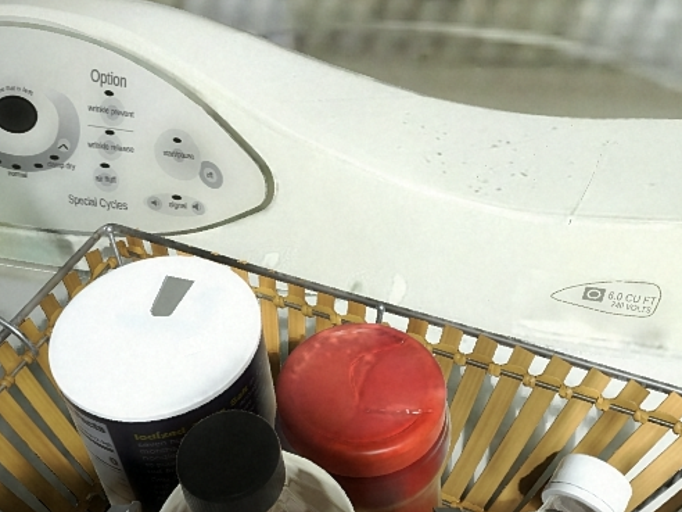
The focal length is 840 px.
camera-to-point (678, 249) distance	475mm
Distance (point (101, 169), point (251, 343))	261mm
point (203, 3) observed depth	810mm
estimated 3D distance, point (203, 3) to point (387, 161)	391mm
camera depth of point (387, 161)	509mm
